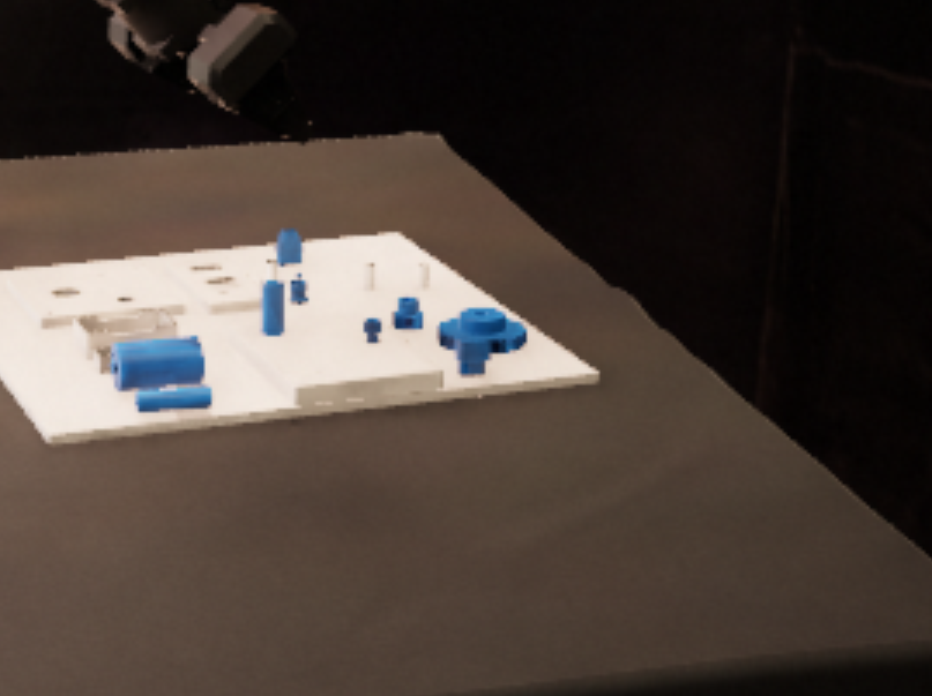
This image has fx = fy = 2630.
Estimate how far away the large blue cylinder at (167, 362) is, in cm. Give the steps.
Actual span ~ 6.3 cm
Opposite edges: (111, 367), (204, 359)
Apparent span = sqrt((204 - 111)**2 + (367 - 359)**2) = 93 px
Depth = focal length * actual span / apparent span = 2630 * 6.3 / 93 = 178.2 cm
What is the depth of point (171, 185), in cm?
233.0
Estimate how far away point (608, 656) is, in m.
1.36
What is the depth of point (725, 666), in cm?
134.8
